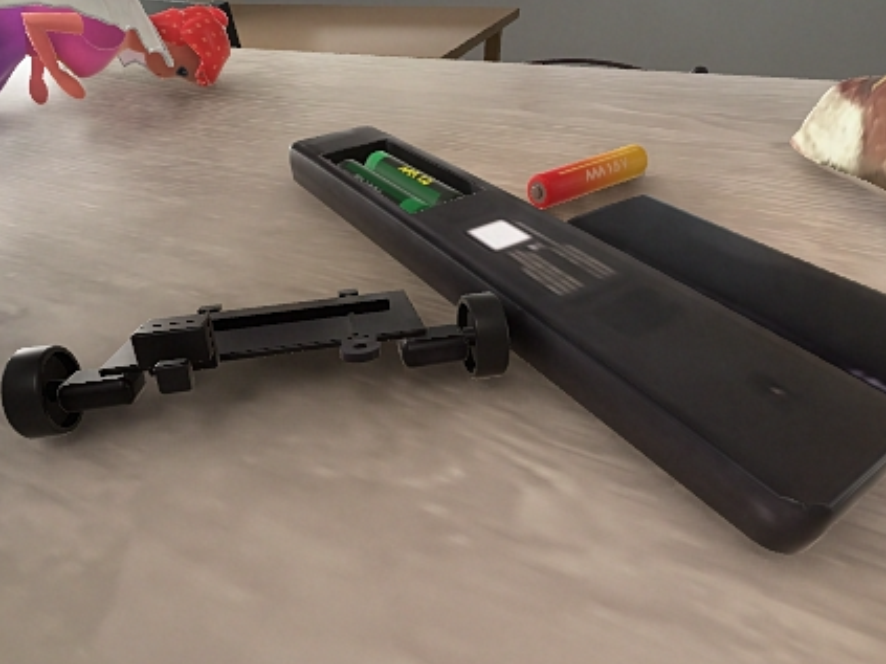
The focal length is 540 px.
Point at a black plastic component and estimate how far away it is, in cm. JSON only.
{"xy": [32, 399], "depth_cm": 8.8}
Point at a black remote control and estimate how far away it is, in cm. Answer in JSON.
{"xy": [713, 417], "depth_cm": 7.9}
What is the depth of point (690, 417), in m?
0.079
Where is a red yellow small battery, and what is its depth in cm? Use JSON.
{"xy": [600, 174], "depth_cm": 16.4}
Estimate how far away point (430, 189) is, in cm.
14.8
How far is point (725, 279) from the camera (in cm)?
11.8
